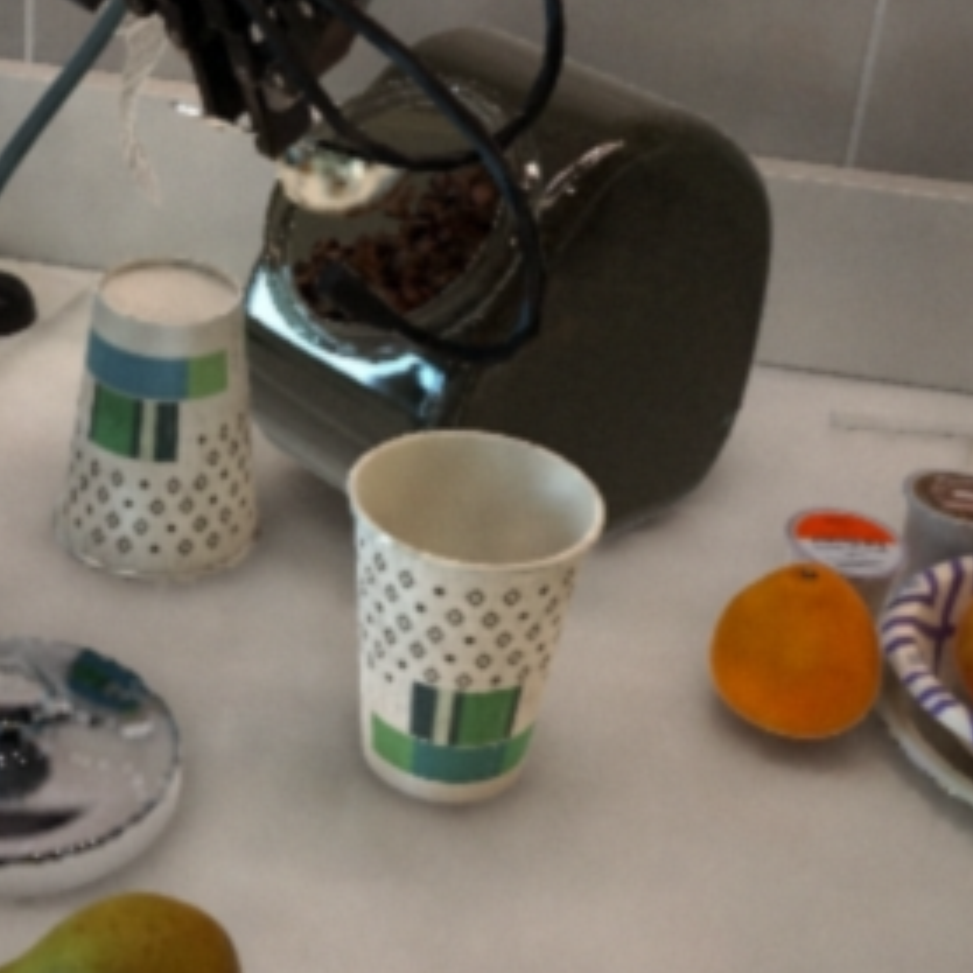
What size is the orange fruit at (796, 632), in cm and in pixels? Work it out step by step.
True span ≈ 6.5 cm
Endpoints: (796, 564), (796, 738)
Apparent span = 738 - 564 = 174 px
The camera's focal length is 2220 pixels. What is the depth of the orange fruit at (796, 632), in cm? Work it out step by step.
Distance from the camera = focal length × true span / apparent span = 2220 × 6.5 / 174 = 82.9 cm
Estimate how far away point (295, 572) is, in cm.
92.9
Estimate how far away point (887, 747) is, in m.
0.846
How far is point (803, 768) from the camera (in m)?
0.834
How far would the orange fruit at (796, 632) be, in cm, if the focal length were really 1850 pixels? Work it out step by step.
Distance from the camera = focal length × true span / apparent span = 1850 × 6.5 / 174 = 69.1 cm
